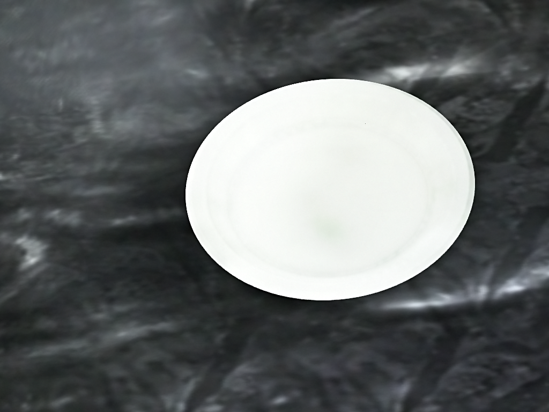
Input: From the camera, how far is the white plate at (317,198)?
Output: 1.71m
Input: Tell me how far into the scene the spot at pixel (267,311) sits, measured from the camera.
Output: 1.64m
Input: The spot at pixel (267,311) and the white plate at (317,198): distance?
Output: 0.12m
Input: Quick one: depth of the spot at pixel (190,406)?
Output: 1.59m
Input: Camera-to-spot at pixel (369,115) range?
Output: 1.76m
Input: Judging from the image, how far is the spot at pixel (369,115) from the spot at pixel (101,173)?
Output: 0.23m
